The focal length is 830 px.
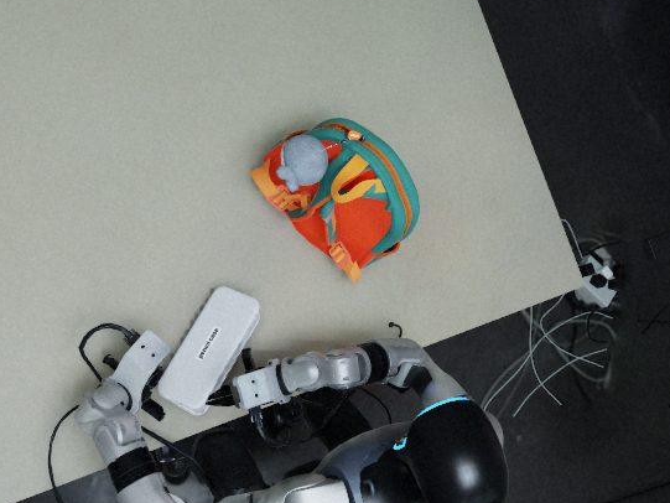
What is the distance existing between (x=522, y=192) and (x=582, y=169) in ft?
3.705

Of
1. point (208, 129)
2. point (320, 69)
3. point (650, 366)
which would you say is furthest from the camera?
point (650, 366)

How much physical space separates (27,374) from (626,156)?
6.990 ft

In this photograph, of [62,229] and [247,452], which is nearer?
[62,229]

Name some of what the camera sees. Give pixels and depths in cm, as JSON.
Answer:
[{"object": "white pencil case", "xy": [207, 347], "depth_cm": 131.9}]

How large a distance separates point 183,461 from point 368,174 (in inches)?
41.23

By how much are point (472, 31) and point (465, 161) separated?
0.930 feet

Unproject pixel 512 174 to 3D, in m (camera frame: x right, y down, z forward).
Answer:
(0.354, -0.155, 1.651)

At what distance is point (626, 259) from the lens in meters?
2.671

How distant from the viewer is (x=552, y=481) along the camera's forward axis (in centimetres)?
242.2

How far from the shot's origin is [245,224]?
143.8 cm

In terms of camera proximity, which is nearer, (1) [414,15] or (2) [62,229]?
(2) [62,229]

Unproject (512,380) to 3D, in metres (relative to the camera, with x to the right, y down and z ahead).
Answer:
(0.521, 0.381, 2.440)

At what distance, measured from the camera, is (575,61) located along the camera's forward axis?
2762 millimetres

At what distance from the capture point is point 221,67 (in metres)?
1.480

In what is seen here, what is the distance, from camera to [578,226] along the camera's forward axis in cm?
263.3

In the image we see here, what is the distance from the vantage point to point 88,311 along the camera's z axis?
4.329 feet

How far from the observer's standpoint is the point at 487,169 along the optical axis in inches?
64.29
